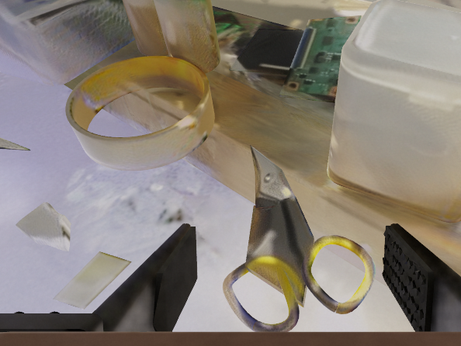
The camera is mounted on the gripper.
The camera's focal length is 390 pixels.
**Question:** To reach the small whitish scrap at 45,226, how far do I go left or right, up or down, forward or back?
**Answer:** The move is 4.7 inches to the left, 0.2 inches up and 0.8 inches forward.

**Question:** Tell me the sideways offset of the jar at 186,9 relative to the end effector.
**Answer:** Roughly 2.4 inches to the left.

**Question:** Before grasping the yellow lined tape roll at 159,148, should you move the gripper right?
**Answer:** No

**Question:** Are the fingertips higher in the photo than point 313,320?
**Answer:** Yes.

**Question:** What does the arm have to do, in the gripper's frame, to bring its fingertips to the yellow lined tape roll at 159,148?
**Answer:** The TCP reaches the yellow lined tape roll at 159,148 after a tool-frame translation of 2.8 inches to the left, 1.6 inches up and 2.1 inches forward.

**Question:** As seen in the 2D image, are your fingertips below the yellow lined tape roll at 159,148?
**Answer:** Yes.

